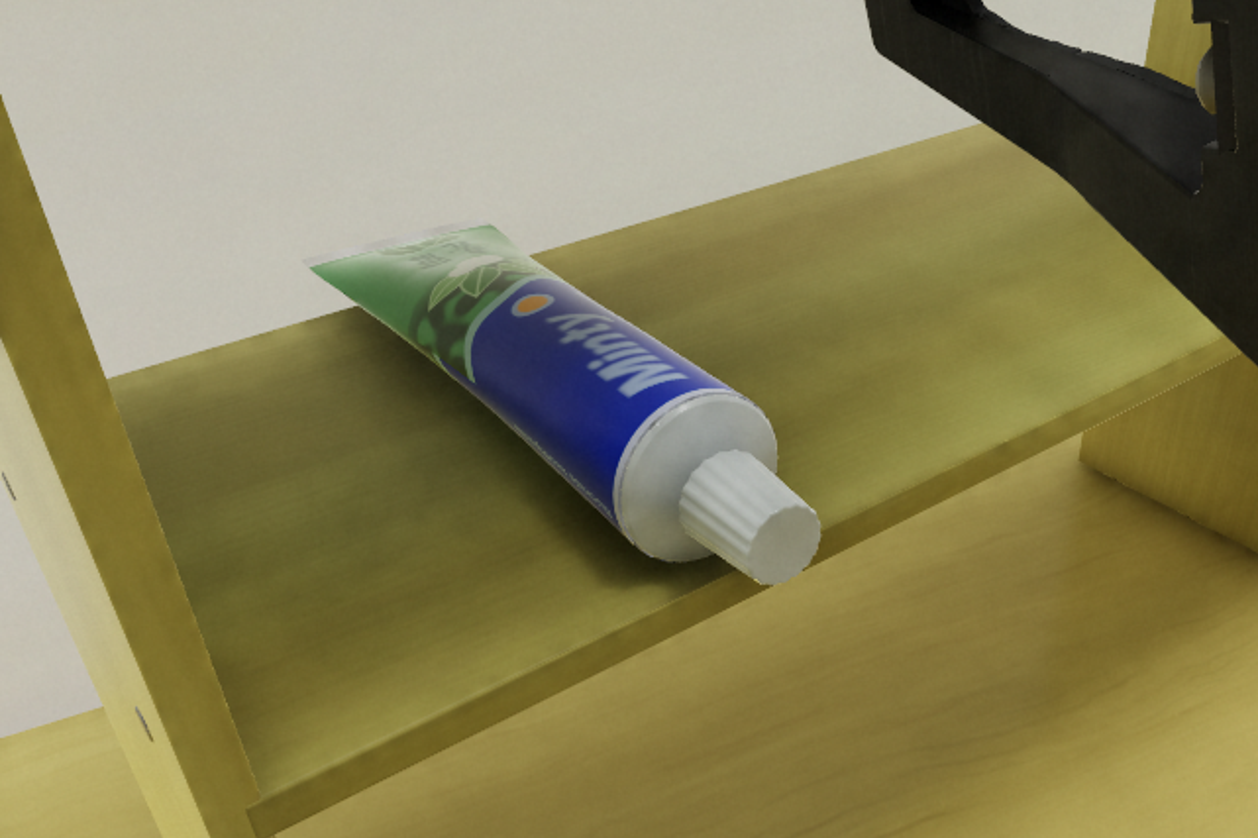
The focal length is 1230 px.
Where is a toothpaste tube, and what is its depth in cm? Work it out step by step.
Location: (536, 383)
Opposite edges: (498, 417), (596, 302)
Apparent size = √((596 − 498)² + (417 − 302)²) = 151 px
Real size ≈ 3.0 cm
Depth = focal length × real size / apparent size = 1230 × 3.0 / 151 = 24.4 cm
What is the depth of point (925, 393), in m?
0.273
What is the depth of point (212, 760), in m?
0.171
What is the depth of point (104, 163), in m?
0.356
